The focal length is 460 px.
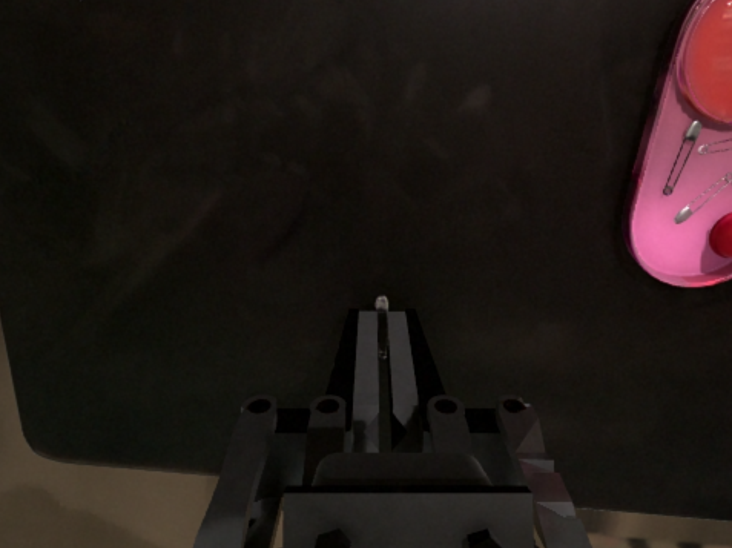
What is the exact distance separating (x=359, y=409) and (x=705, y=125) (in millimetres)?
172

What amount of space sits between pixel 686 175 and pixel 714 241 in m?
0.031

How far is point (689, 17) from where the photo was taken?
0.157m

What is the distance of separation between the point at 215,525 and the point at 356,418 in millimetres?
53

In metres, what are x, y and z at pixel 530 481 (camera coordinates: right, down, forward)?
(0.035, 0.045, 0.099)

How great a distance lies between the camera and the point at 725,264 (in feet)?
0.645

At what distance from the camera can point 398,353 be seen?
6.26 inches

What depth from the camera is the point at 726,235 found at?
7.24 inches

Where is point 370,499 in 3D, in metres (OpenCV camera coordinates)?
(0.001, 0.024, 0.050)

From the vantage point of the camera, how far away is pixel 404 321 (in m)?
0.181

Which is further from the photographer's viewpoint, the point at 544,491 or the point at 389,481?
the point at 544,491

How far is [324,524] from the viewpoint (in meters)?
0.050

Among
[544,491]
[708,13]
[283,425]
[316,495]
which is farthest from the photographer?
[708,13]

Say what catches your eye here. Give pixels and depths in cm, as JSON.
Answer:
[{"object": "pink oval tray", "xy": [669, 257], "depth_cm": 19.6}]

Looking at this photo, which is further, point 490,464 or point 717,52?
point 717,52

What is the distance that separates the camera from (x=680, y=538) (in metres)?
0.442

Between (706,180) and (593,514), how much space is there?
371 millimetres

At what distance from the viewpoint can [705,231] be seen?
0.192 meters
